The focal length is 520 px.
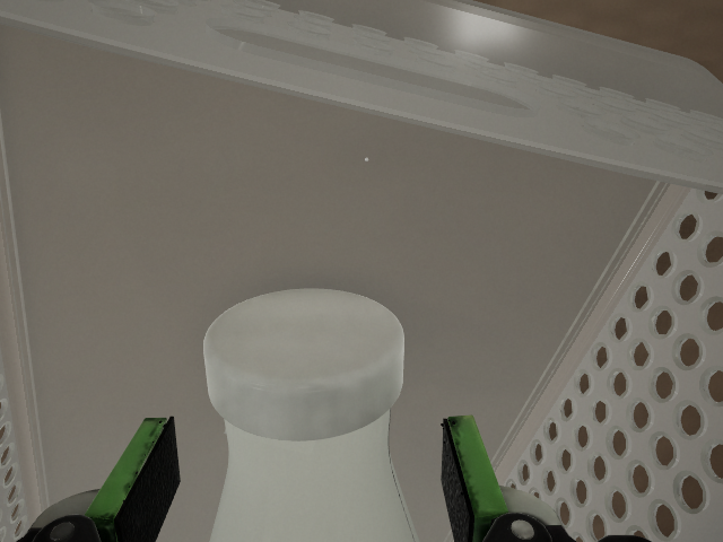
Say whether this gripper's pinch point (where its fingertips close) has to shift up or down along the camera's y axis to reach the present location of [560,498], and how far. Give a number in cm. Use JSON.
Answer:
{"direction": "down", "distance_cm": 2.7}

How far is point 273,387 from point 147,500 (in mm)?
46

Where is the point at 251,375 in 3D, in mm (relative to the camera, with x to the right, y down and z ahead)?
(-25, 24, 116)

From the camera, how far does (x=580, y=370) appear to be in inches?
6.94

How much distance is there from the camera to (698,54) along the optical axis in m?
0.131

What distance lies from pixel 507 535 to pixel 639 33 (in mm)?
120

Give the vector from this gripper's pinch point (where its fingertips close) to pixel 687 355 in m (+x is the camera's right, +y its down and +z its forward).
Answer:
(0.130, -0.019, 0.024)

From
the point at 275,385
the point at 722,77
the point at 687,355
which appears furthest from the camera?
the point at 687,355

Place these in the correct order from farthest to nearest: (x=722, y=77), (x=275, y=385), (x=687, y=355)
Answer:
(x=687, y=355) > (x=722, y=77) > (x=275, y=385)

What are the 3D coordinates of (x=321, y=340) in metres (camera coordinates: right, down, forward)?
(-0.010, 0.018, 0.130)

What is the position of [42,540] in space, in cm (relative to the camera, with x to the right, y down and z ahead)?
(-6.4, 5.4, 10.1)

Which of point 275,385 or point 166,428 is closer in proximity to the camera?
point 275,385

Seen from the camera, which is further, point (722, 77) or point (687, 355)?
point (687, 355)

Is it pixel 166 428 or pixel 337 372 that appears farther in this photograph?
pixel 166 428

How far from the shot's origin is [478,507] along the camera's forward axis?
0.375ft

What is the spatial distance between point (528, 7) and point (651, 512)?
13.2 centimetres

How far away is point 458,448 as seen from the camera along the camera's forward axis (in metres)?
0.133

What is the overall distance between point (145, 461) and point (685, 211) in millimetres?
157

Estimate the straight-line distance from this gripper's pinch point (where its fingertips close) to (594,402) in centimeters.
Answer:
9.1

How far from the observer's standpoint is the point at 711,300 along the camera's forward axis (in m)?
0.131

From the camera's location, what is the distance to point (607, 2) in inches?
4.90

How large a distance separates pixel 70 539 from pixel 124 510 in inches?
0.48

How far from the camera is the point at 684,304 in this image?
0.139 m

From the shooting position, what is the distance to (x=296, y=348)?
0.127 meters

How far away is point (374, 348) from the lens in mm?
127

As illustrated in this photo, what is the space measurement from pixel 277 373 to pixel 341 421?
0.062ft

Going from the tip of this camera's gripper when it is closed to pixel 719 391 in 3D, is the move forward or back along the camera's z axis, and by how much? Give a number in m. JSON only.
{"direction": "forward", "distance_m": 0.034}
